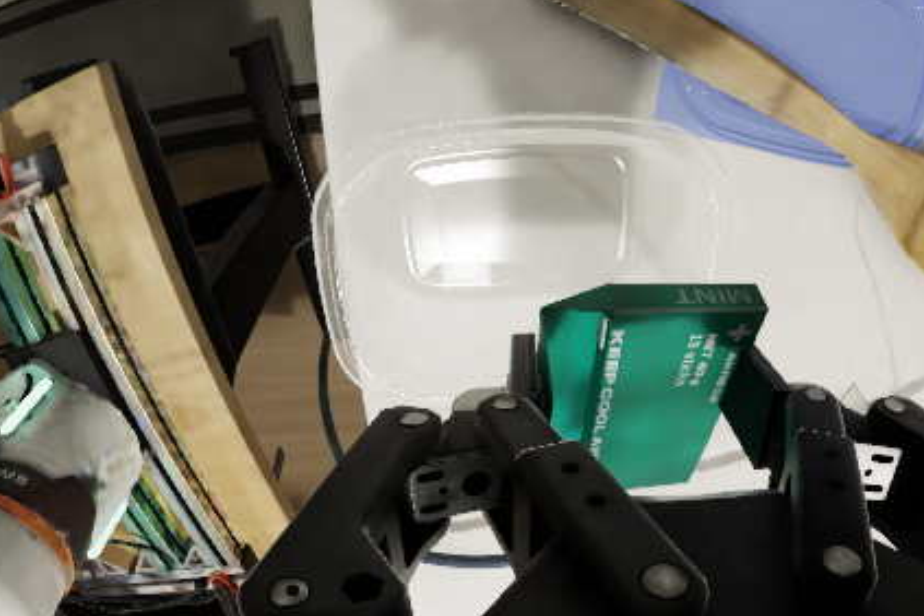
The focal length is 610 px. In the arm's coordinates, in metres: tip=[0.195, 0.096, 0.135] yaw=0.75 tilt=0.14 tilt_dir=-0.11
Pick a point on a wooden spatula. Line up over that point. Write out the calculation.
Wooden spatula: at (922, 195)
Where the gripper would land: (557, 213)
Offset right in the picture ≈ 0.199 m
Offset up in the picture ≈ 0.020 m
Picture right, in the arm's axes = (cos(yaw), sin(yaw)) = (cos(0.75), sin(0.75)) = (0.732, 0.682)
Picture up, in the arm's axes = (-sin(yaw), cos(yaw)) = (-0.682, 0.732)
Move = offset right × picture right + offset up × picture up = 0.199 × (0.732, 0.682) + 0.020 × (-0.682, 0.732) = (0.132, 0.150) m
Goal = tip + move = (0.195, 0.096) + (0.132, 0.150) = (0.327, 0.246) m
Distance to move = √(0.132² + 0.150²) = 0.200 m
Lined up before the move (within 0.02 m)? 0.200 ≥ 0.02, so no
